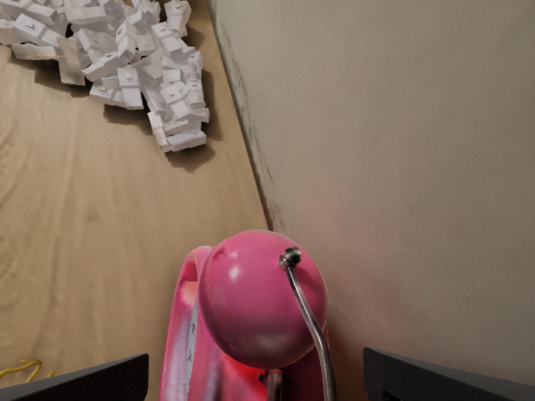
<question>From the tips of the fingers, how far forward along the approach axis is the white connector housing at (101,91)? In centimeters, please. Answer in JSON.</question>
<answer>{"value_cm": 7.6}</answer>
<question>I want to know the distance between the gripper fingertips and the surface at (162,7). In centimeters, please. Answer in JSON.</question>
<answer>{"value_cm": 28.7}</answer>
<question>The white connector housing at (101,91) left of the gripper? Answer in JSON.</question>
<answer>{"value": true}</answer>
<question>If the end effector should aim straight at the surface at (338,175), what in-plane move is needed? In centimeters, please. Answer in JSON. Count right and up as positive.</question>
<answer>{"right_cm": 3.8, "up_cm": 7.5}</answer>
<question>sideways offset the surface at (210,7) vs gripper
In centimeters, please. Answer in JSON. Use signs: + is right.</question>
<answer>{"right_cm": -5.3}</answer>
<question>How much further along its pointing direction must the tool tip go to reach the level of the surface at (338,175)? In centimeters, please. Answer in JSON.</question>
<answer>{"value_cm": 2.2}</answer>
